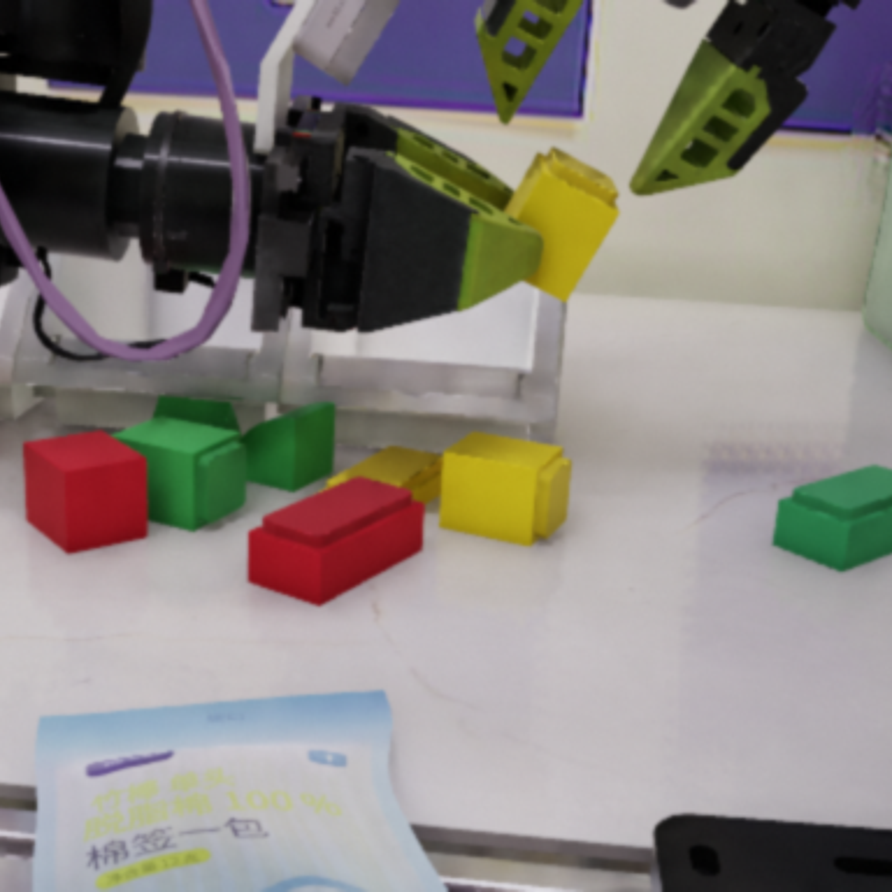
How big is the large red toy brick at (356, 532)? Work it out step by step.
Actual size ≈ 7.2 cm
Endpoints: (248, 579), (424, 504)
Size in pixels = √((424 − 248)² + (579 − 504)²) = 191 px
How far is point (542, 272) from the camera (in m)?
0.47
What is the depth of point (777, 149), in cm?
96.3
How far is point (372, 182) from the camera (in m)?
0.43
